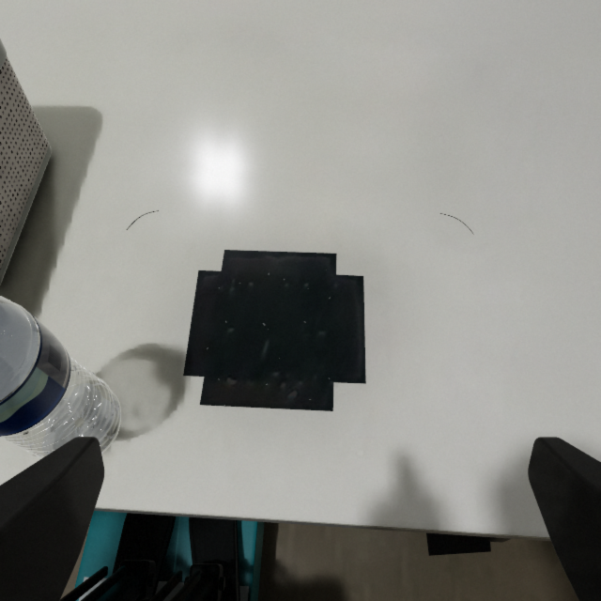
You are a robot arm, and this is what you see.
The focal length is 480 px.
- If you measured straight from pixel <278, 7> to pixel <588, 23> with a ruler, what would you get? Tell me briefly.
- I get 15.5in.
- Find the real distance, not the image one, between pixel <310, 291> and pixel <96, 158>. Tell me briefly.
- ~11.0in
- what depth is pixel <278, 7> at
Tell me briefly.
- It's 25.2in away.
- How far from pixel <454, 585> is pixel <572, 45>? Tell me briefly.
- Approximately 39.3in.
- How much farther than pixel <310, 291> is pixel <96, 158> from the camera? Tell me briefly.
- Close to 3.4in.
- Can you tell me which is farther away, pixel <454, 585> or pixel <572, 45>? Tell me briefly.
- That's pixel <454, 585>.
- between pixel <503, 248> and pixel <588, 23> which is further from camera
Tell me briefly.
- Probably pixel <588, 23>.
